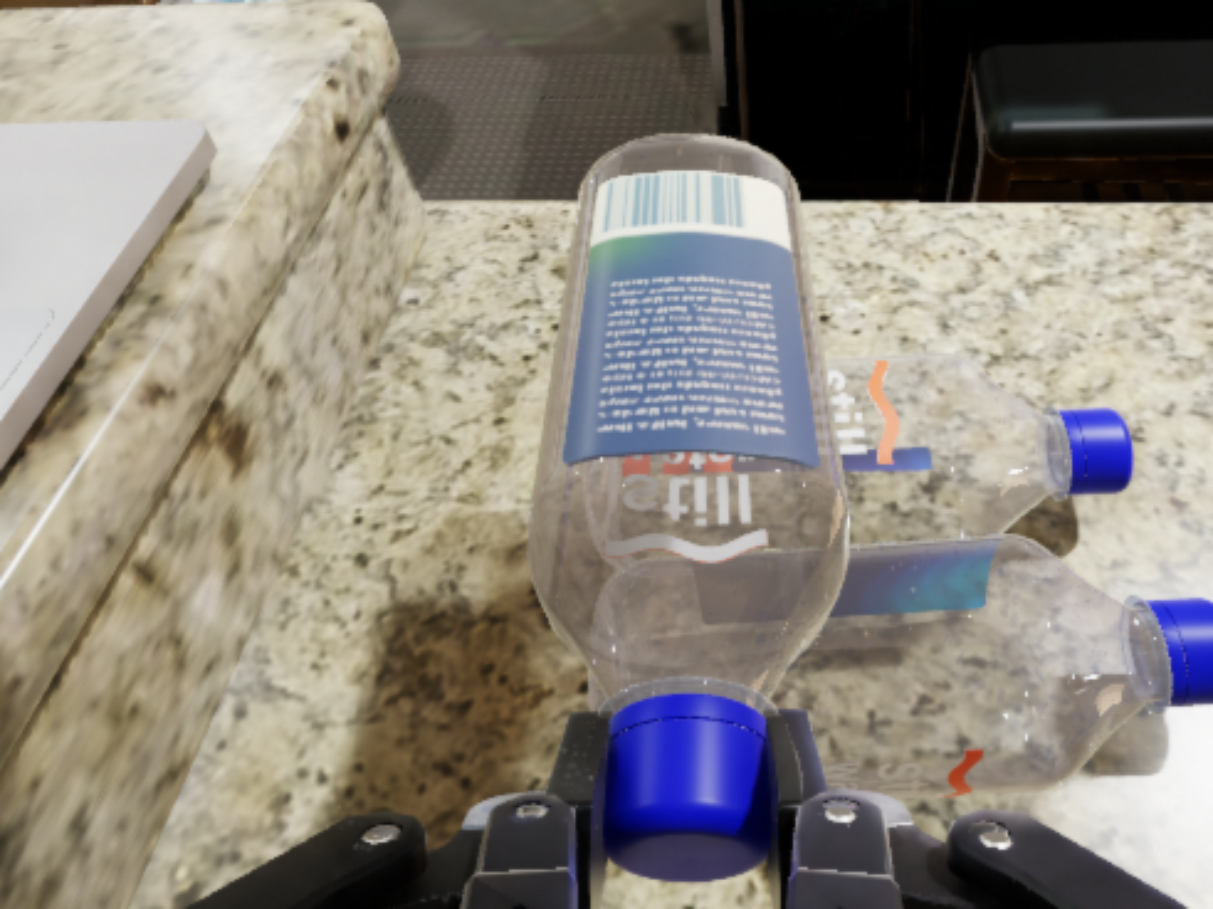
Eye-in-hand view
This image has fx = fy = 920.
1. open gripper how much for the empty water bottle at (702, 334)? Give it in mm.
59 mm
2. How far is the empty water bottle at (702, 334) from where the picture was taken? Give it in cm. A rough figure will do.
19 cm
